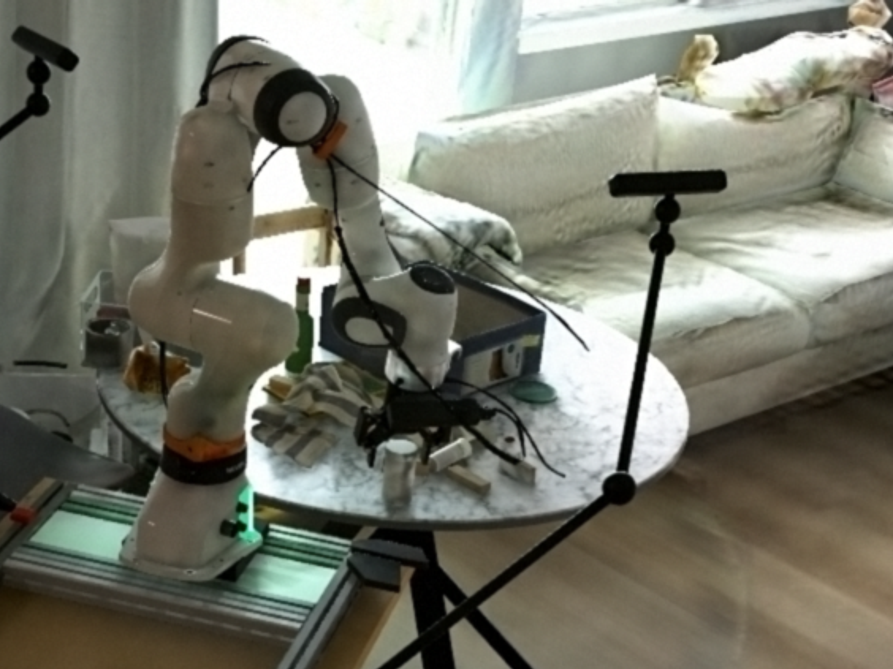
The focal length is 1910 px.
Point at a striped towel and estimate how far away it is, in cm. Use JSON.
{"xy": [352, 396], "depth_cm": 310.8}
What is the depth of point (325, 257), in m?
4.653
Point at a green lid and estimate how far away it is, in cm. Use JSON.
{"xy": [532, 389], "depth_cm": 337.4}
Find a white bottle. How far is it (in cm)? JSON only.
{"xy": [399, 487], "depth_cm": 292.3}
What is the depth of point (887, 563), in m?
4.498
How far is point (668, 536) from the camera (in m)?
4.509
